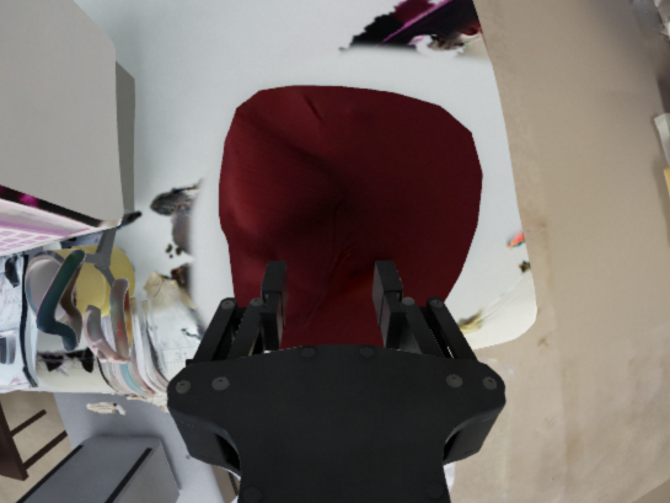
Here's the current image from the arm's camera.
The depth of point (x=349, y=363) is 0.10 metres.
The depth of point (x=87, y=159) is 0.16 metres.
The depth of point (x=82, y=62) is 0.15 metres.
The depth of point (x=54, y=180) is 0.13 metres.
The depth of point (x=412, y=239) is 0.25 metres.
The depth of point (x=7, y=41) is 0.09 metres.
